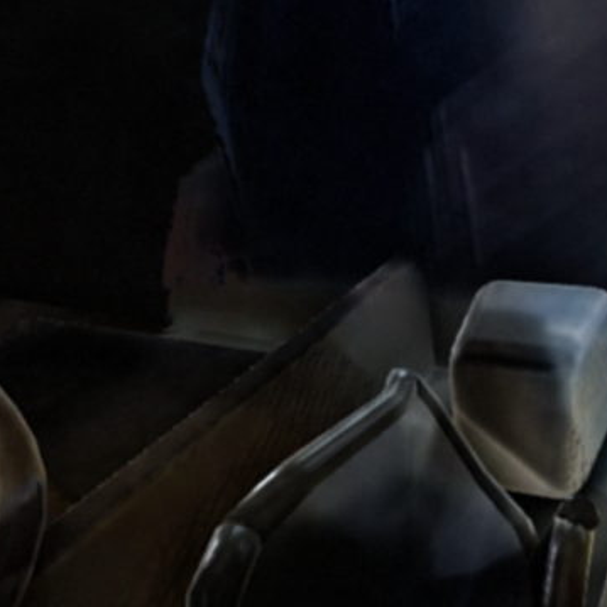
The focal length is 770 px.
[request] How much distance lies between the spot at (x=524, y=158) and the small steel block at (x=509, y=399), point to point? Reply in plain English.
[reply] The direct distance between the spot at (x=524, y=158) and the small steel block at (x=509, y=399) works out to 3.8 cm.
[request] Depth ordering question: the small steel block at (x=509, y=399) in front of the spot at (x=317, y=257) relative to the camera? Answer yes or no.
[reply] yes
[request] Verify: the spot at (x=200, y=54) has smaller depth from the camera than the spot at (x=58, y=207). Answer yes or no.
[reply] yes
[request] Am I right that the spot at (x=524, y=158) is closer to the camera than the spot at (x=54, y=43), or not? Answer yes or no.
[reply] yes
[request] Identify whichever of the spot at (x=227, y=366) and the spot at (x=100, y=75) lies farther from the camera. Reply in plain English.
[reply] Comparing the spot at (x=100, y=75) and the spot at (x=227, y=366), the more distant object is the spot at (x=100, y=75).
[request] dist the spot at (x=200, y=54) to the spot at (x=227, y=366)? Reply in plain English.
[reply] The segment joining the spot at (x=200, y=54) and the spot at (x=227, y=366) has a length of 5.6 cm.
